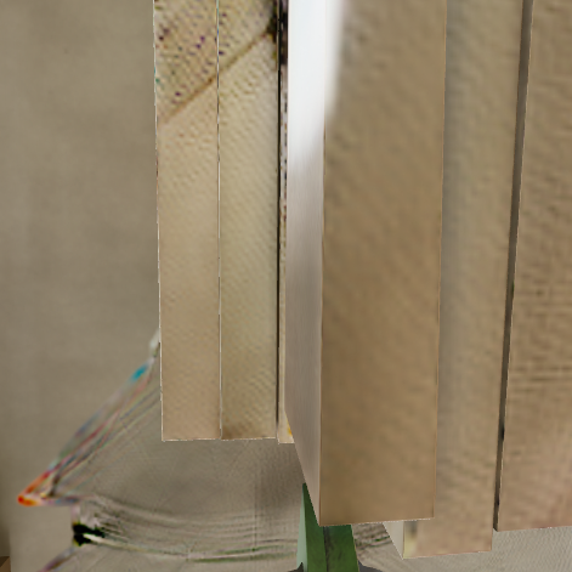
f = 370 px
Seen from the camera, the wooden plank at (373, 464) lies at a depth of 8.4 cm.
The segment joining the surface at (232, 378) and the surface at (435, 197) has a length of 13.5 cm.
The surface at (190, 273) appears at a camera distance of 18.1 cm.
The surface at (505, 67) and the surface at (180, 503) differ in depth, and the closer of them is the surface at (505, 67).
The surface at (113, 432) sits 35.8 cm from the camera.
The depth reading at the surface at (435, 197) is 8.7 cm.
